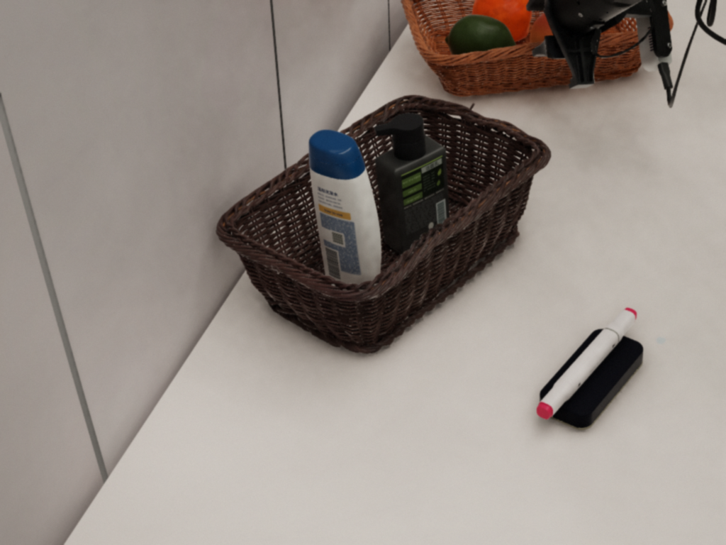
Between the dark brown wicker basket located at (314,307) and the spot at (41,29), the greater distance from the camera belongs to the dark brown wicker basket located at (314,307).
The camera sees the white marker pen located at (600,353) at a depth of 1.19 m.
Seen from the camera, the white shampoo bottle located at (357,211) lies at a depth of 1.23 m.
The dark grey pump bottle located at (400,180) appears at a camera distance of 1.29 m.
